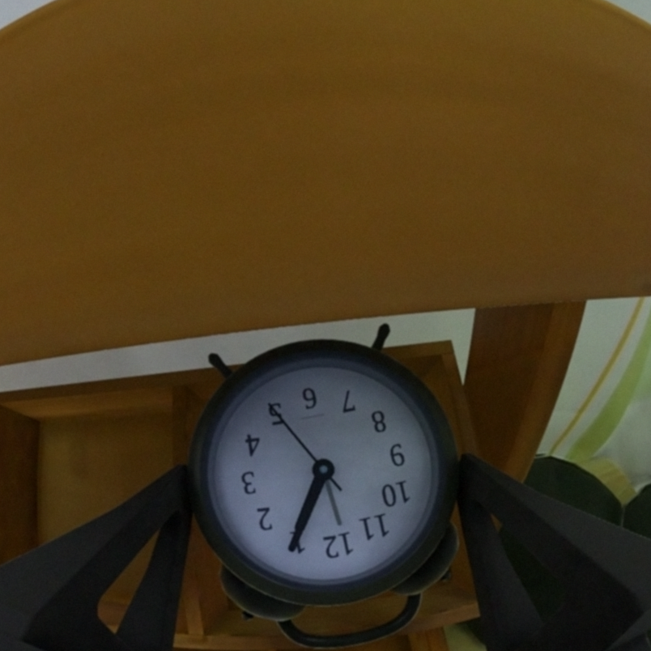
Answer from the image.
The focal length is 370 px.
From the camera, how far is the black round alarm clock at 327,419 (inches)?
4.5 in
What distance is there between the black round alarm clock at 327,419 and the spot at pixel 81,157 (inches)?
3.9 in
How far does the camera sit from the spot at pixel 278,602 (inches)?
3.6 in
